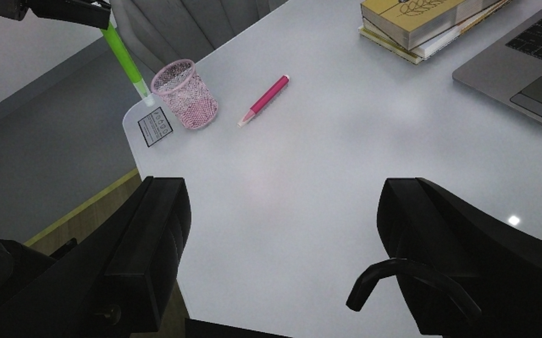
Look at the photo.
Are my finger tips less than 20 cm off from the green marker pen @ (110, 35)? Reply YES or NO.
NO
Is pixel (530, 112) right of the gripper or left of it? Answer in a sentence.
To bring the tool in line with pixel (530, 112), nudge it right.
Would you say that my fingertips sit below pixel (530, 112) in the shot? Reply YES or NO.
YES.
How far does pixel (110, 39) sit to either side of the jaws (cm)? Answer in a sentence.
The side offset from the fingertips to pixel (110, 39) works out to 19 cm to the left.
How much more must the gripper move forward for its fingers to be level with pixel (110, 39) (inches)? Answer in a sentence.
Moving straight along its axis, the tool tip reaches the level of pixel (110, 39) after 13 in.
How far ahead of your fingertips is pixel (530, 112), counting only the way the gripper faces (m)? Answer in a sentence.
Looking down the gripper's axis, the fingertips are behind pixel (530, 112) by 0.30 m.
